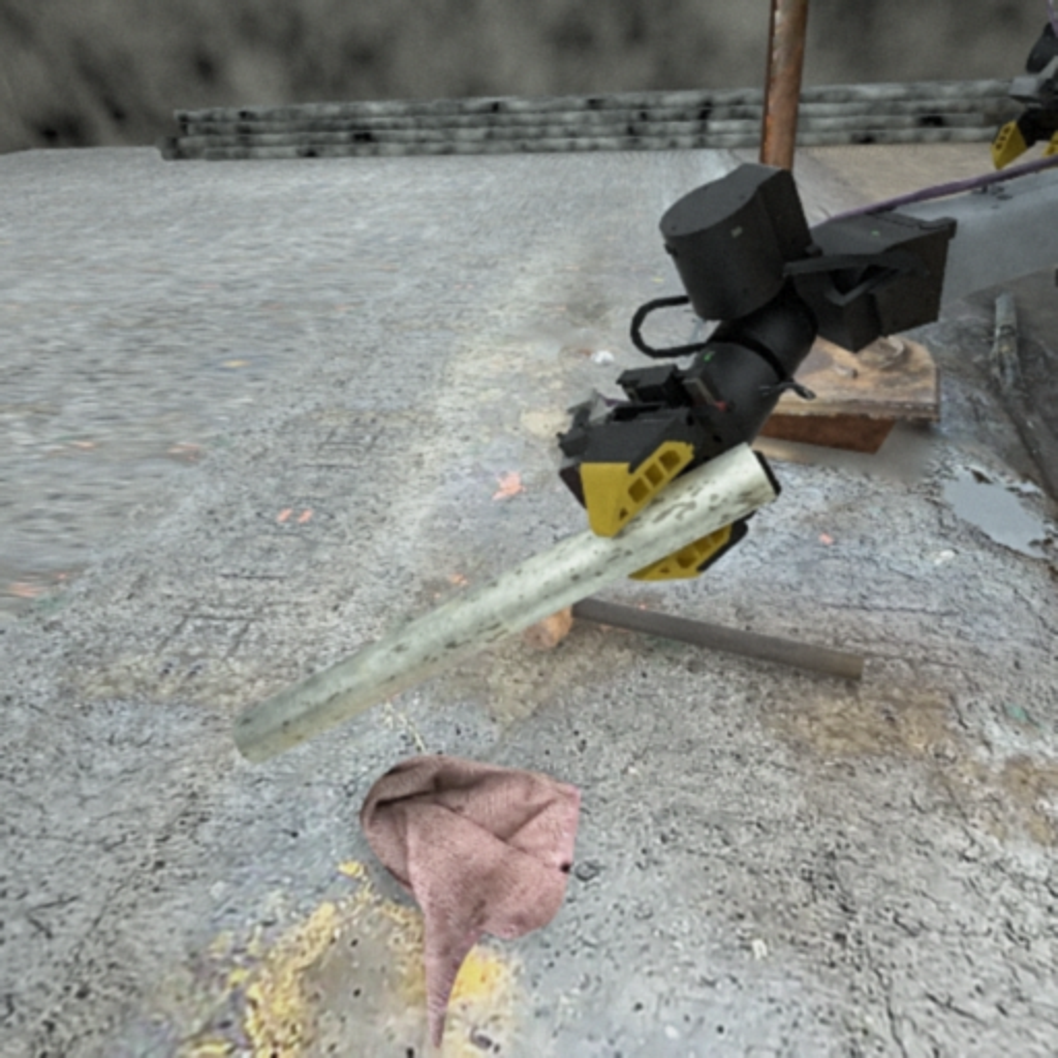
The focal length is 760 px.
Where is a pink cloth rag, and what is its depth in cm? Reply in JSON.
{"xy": [492, 823], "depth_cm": 51.2}
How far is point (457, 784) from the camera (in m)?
0.529
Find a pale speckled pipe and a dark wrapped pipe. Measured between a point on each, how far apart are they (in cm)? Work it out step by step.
Pale speckled pipe: at (581, 567), depth ≈ 40.6 cm
Dark wrapped pipe: at (1011, 387), depth ≈ 110.5 cm
Difference in the image plane ≈ 71.5 cm
Depth difference = 110.5 − 40.6 = 69.9 cm
Straight-line distance = √(difference in the image plane² + depth difference²) = √(71.5² + 69.9²) = 100.0 cm
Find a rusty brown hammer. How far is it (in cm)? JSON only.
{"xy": [837, 658], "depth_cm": 62.8}
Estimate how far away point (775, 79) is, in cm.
89.1
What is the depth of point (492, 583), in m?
0.426
